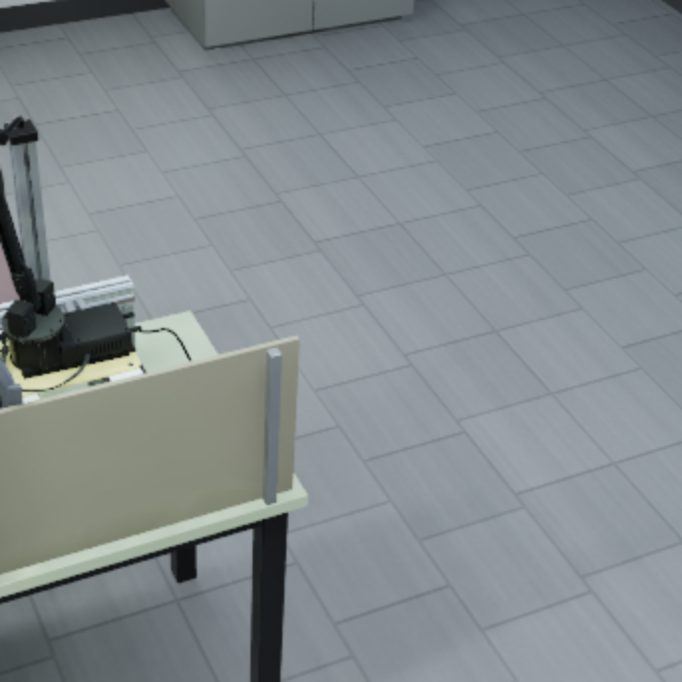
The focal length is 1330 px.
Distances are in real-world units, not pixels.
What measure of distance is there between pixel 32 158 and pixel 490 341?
6.364ft

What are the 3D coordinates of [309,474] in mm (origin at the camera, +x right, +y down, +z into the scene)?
(-81, 342, 3408)

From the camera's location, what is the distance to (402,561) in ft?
10.459

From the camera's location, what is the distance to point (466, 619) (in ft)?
10.031

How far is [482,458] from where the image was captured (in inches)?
137.53

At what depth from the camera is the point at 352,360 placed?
12.410 ft

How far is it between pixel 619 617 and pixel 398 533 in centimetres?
56.3

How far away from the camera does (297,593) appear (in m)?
3.089

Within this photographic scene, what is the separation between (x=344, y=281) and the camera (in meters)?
4.084

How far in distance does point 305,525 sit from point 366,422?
0.424 meters

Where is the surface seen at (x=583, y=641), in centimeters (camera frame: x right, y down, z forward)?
(55.6, 68.7, 302.6)

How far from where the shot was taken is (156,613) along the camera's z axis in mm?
3018

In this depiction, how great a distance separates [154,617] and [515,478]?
1017mm

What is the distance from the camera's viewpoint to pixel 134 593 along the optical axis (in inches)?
120.49

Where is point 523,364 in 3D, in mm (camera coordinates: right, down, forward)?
(522, 69, 3813)

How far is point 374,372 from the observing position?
12.291 feet

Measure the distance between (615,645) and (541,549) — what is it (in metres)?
0.320

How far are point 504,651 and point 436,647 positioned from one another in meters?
0.153
